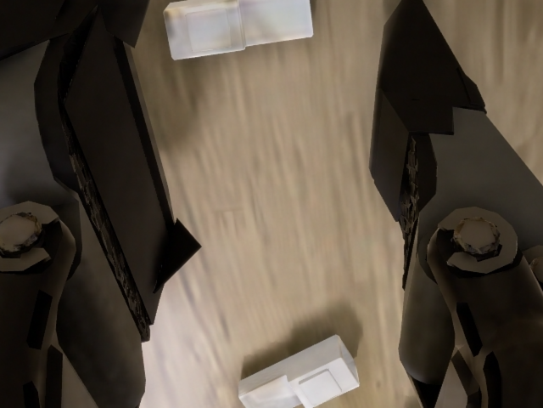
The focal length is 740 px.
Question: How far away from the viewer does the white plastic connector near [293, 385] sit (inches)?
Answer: 6.3

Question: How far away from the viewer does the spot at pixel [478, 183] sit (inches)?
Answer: 3.9

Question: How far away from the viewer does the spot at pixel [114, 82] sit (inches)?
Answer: 3.9

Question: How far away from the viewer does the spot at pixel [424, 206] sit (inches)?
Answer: 3.8

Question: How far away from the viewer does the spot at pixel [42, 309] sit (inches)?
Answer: 3.0

